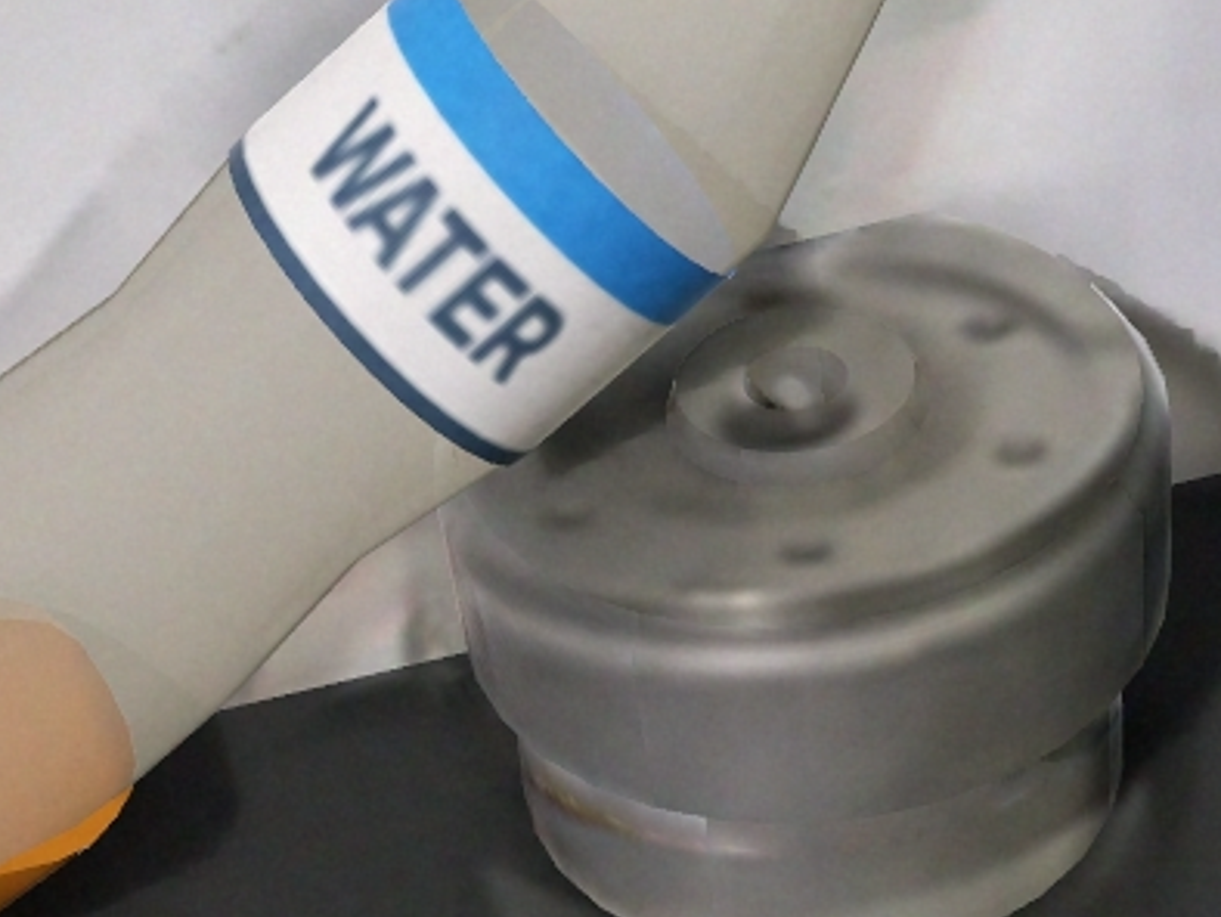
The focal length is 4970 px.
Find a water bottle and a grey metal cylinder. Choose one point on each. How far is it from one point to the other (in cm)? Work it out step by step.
Water bottle: at (546, 175), depth ~ 69.6 cm
Grey metal cylinder: at (962, 429), depth ~ 74.9 cm
Difference in the image plane ~ 7.0 cm
Depth difference = 74.9 - 69.6 = 5.3 cm
Total distance = sqrt(difference in the image plane**2 + depth difference**2) = sqrt(7.0**2 + 5.3**2) = 8.8 cm
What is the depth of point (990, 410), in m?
0.752
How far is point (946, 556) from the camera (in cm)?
72.7
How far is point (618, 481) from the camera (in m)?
0.745
